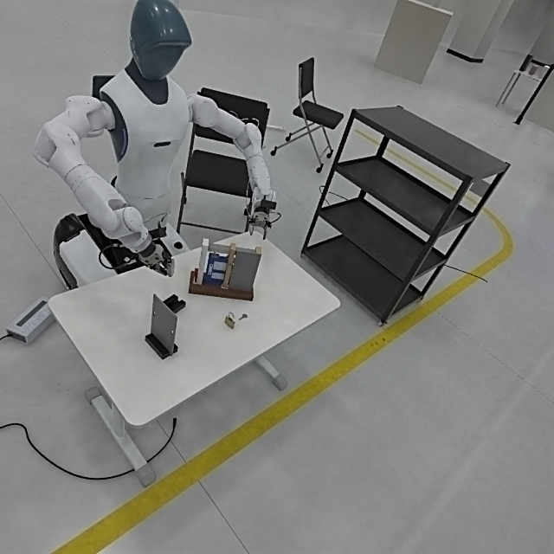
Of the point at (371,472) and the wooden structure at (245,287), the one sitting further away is the point at (371,472).
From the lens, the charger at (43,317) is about 2.0 meters away.
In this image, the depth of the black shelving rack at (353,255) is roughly 3.1 meters.
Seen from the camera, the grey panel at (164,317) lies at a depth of 1.3 meters.
